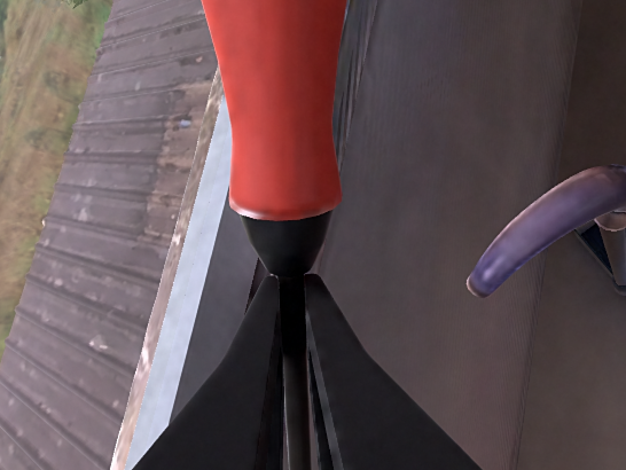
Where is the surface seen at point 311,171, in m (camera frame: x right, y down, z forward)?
(0.000, -0.012, 0.087)

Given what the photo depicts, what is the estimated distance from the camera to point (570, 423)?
0.911 metres

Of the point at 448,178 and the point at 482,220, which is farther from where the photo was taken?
the point at 482,220

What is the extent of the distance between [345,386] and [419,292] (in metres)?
0.384

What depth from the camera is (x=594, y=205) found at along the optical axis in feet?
0.848

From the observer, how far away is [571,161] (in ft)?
3.239

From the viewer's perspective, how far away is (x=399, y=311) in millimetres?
412

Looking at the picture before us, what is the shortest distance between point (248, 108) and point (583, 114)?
108.8 centimetres

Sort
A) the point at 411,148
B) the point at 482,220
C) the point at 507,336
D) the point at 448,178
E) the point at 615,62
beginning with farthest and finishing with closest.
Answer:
the point at 615,62 > the point at 507,336 > the point at 482,220 > the point at 448,178 > the point at 411,148

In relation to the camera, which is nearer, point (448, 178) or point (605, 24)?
point (448, 178)

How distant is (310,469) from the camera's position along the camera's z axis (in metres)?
0.131

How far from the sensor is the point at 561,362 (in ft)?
3.068

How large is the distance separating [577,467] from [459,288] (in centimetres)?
57.5

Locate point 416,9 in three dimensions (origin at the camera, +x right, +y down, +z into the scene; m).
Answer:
(0.080, -0.175, 0.371)

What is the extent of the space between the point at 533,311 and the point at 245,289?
29.90 inches

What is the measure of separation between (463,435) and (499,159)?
336mm

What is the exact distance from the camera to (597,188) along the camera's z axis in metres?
0.258

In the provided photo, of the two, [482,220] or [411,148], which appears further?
[482,220]

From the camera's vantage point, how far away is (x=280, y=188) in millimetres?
87

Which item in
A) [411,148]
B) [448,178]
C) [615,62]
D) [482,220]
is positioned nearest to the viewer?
[411,148]

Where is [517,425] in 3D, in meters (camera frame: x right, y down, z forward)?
(0.357, 0.330, 0.904)

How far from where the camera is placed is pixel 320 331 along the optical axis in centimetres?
8.4
